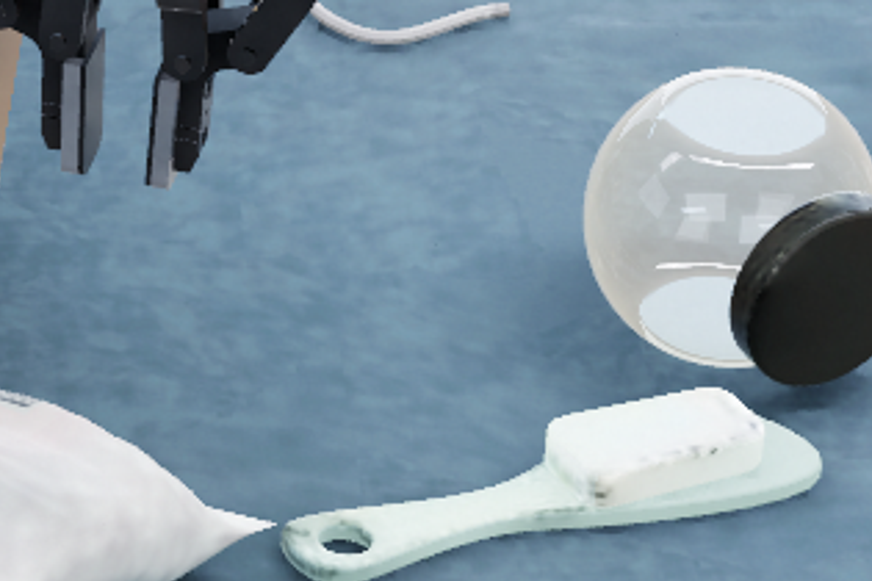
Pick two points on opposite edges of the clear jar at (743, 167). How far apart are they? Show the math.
Physical span ≈ 9.3 cm
Endpoints: (624, 320), (808, 85)
Span in pixels = √((808 − 624)² + (320 − 85)²) = 298 px
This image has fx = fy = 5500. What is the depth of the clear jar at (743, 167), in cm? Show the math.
Depth = focal length × physical span / span in pixels = 5500 × 9.3 / 298 = 171.6 cm
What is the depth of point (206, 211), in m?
1.775
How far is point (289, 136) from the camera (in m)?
1.814
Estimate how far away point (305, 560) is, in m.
1.620
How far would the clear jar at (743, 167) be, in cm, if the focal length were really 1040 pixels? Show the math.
Depth = focal length × physical span / span in pixels = 1040 × 9.3 / 298 = 32.5 cm
